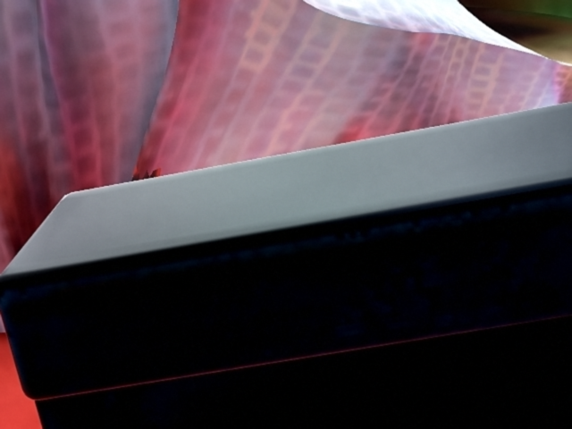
- the black box at <431, 238> distance from viewpoint (mm): 511
- range to the point at <309, 54> (mm): 696
- straight-line distance the black box at <431, 238> to the point at <525, 86> (mm): 259
